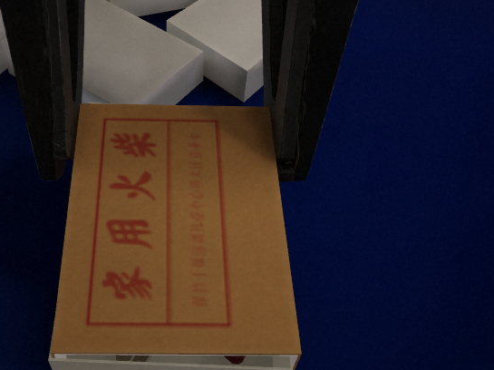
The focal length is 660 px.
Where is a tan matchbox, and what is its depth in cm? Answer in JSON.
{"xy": [129, 282], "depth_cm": 10.1}
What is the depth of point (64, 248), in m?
0.105
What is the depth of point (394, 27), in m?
0.233
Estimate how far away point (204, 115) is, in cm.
12.4
